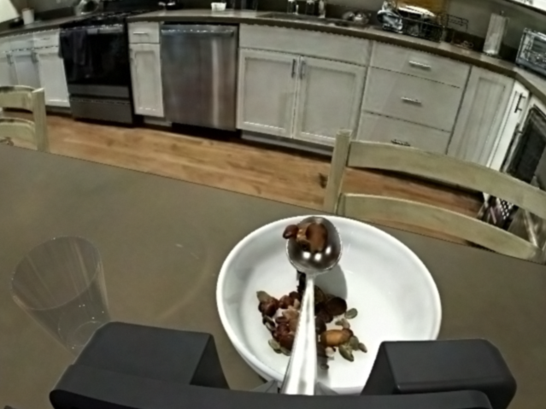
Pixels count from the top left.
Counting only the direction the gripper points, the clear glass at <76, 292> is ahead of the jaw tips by 104mm.
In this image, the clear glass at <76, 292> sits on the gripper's left.
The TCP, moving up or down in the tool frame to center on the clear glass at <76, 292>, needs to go 31mm down.
